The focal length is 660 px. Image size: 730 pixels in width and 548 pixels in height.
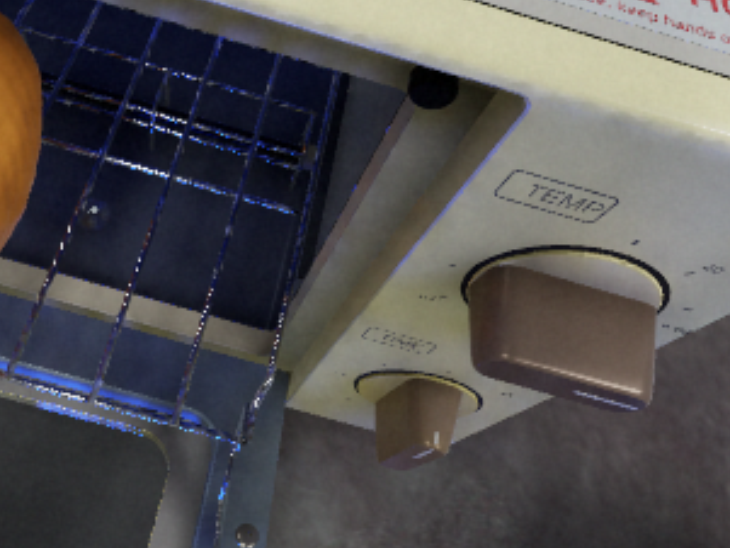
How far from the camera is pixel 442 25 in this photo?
8.9 cm

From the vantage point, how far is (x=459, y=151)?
120 millimetres

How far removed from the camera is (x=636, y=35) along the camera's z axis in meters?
0.10

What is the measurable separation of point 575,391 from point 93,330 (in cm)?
15.1

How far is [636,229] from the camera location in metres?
0.12

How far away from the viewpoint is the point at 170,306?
0.745 feet

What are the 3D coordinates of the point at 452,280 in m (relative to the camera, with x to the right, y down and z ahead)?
(0.017, 0.001, 0.142)

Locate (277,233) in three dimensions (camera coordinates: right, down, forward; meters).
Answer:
(-0.038, -0.017, 0.269)

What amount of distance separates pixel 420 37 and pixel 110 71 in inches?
9.14

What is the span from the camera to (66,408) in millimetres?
192

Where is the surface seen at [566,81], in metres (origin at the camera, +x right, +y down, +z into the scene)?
(0.026, -0.026, 0.093)

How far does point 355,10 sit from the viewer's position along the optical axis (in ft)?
0.28

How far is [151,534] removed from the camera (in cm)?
17.7

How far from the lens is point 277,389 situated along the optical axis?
0.725 feet

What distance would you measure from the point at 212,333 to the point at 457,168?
0.14 m
